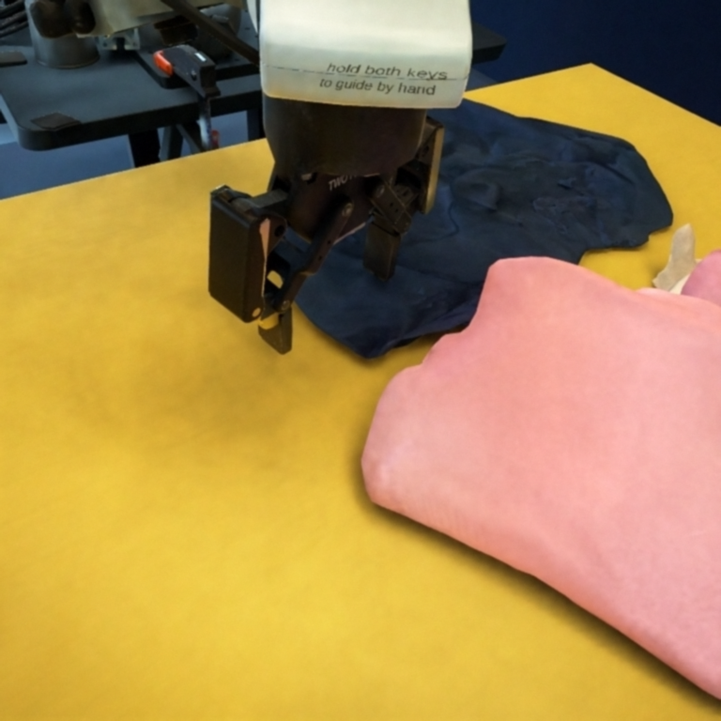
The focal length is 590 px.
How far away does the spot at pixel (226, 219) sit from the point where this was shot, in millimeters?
around 254 mm
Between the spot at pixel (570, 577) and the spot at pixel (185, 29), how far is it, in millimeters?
around 296 mm
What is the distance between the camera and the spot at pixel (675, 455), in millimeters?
around 248 mm
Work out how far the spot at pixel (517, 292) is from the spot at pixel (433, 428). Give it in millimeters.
around 72 mm
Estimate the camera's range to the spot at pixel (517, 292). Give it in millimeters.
around 262 mm
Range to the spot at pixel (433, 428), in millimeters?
around 267 mm
